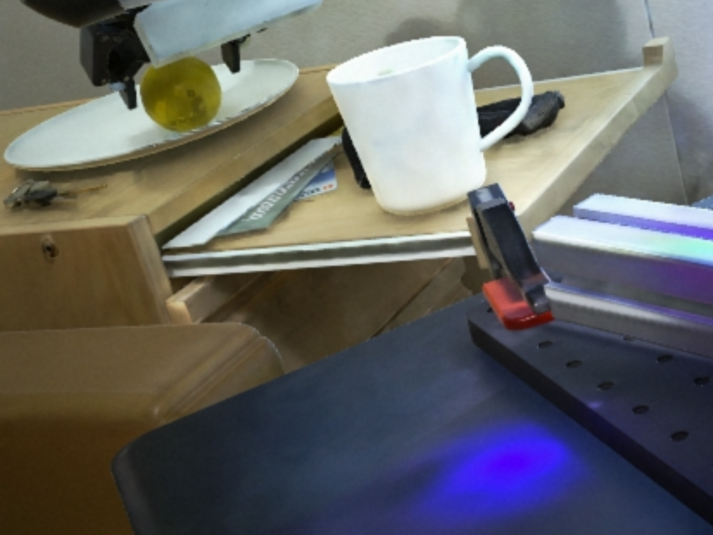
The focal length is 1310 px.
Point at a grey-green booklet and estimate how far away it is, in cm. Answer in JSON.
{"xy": [258, 218], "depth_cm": 96.0}
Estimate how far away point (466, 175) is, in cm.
88.3
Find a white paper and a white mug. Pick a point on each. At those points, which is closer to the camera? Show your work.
White paper: pixel (223, 214), depth ≈ 98.6 cm
White mug: pixel (430, 128), depth ≈ 85.8 cm
Comparison: 85.8 < 98.6
Answer: white mug
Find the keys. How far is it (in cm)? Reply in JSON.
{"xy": [45, 197], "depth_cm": 100.2}
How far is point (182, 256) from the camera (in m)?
0.943
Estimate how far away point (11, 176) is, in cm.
114.0
